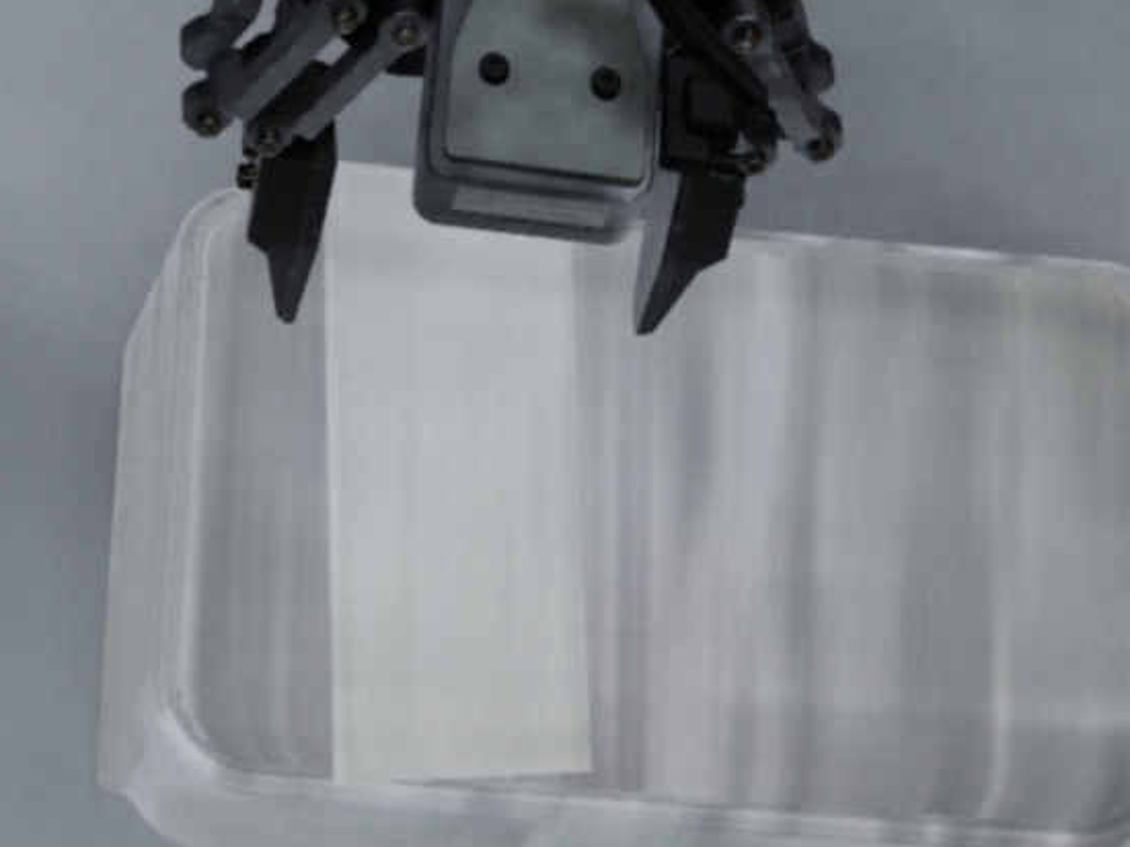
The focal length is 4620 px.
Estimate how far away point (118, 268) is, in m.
1.074
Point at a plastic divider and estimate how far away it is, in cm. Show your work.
Location: (411, 406)
Opposite edges: (326, 473), (581, 464)
Span in pixels = sqrt((581 - 326)^2 + (473 - 464)^2) = 255 px
Real span: about 5.4 cm
Depth = focal length * real span / span in pixels = 4620 * 5.4 / 255 = 97.8 cm
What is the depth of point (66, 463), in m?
1.057
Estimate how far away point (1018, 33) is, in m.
1.123
